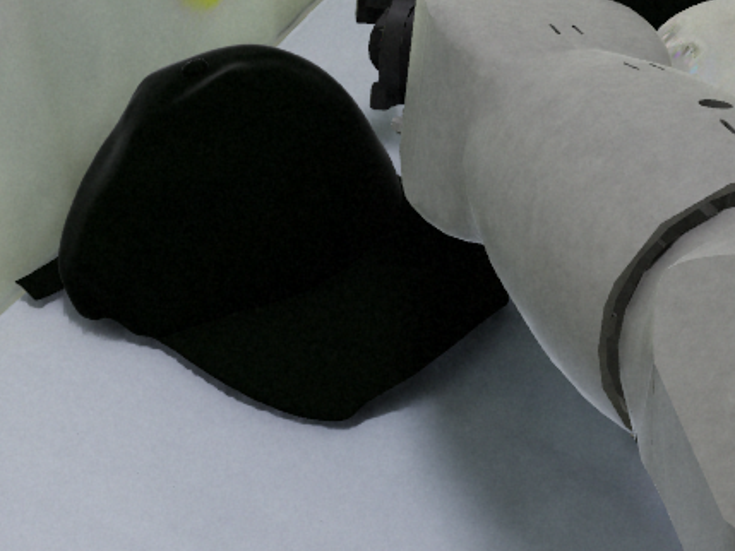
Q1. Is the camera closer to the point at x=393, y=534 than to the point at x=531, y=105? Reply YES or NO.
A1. NO

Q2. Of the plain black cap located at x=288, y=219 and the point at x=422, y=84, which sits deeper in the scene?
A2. The plain black cap located at x=288, y=219

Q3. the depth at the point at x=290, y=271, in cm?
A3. 78 cm

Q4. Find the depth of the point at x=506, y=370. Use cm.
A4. 78 cm

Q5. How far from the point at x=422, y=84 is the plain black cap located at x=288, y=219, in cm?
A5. 16 cm

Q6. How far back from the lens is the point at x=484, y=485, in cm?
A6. 72 cm

